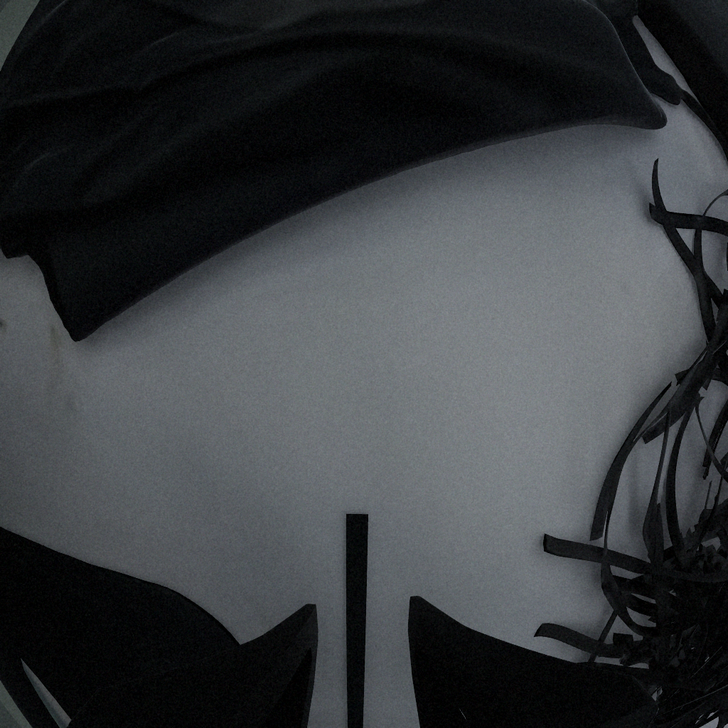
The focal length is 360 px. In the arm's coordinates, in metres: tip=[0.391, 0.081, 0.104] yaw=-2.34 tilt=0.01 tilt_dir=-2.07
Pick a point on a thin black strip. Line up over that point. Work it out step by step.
Thin black strip: at (356, 524)
Spot straight below the gripper: (362, 567)
Gap right in the image ≈ -0.002 m
Gap up in the image ≈ 0.019 m
Image right, in the arm's axes = (cos(yaw), sin(yaw)) = (cos(-2.34), sin(-2.34)) = (-0.696, -0.718)
Image up, in the arm's axes = (-sin(yaw), cos(yaw)) = (0.718, -0.696)
Move = gap right * image right + gap up * image up = -0.002 * (-0.696, -0.718) + 0.019 * (0.718, -0.696) = (0.015, -0.012) m
Target = tip + move = (0.391, 0.081) + (0.015, -0.012) = (0.406, 0.069) m
Distance to move = sqrt(0.015^2 + (-0.012)^2) = 0.019 m
Lined up before the move (within 0.02 m)? 0.019 < 0.02, so yes
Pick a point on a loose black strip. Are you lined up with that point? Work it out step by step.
Loose black strip: at (562, 549)
Spot straight below the gripper: (362, 567)
Gap right in the image ≈ 0.083 m
Gap up in the image ≈ 0.001 m
Image right, in the arm's axes = (cos(yaw), sin(yaw)) = (cos(-2.34), sin(-2.34)) = (-0.696, -0.718)
Image up, in the arm's axes = (-sin(yaw), cos(yaw)) = (0.718, -0.696)
Move = gap right * image right + gap up * image up = 0.083 * (-0.696, -0.718) + 0.001 * (0.718, -0.696) = (-0.057, -0.060) m
Target = tip + move = (0.391, 0.081) + (-0.057, -0.060) = (0.334, 0.021) m
Distance to move = sqrt((-0.057)^2 + (-0.060)^2) = 0.083 m
Lined up (within 0.02 m)? 0.083 >= 0.02, so no
